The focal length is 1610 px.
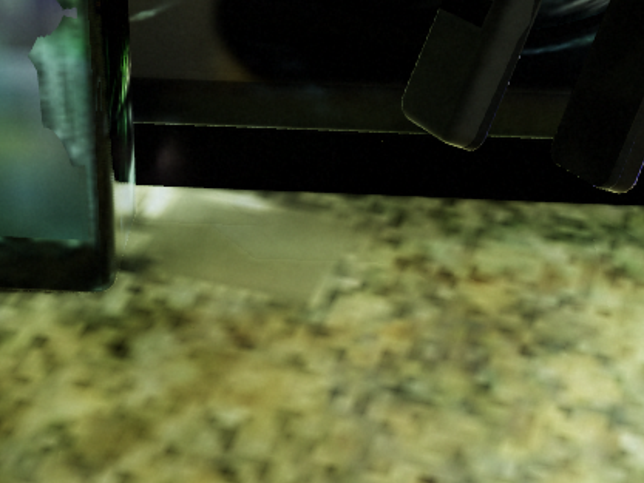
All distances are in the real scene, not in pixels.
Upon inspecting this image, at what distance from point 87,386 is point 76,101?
122mm

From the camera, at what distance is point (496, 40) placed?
0.281 metres

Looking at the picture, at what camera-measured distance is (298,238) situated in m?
0.791

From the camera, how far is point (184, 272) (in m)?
0.765

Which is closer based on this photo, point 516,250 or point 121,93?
point 121,93

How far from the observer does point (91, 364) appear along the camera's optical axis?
708 millimetres

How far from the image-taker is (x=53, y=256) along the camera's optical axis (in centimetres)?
73.5

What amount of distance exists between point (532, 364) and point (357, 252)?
0.372 feet

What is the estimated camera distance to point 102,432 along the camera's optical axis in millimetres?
672

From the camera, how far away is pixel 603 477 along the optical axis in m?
0.657

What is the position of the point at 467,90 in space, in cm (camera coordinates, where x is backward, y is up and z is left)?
(-28.3, 2.7, -2.6)

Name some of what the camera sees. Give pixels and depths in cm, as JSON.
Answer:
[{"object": "dark green glass bottle", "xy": [28, 36], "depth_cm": 67.1}]

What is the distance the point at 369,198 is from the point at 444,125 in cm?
53.7

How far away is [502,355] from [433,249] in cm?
8.6

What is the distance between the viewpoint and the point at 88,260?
73.5cm

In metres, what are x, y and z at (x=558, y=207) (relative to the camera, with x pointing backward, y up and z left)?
(-0.821, 0.017, -0.121)
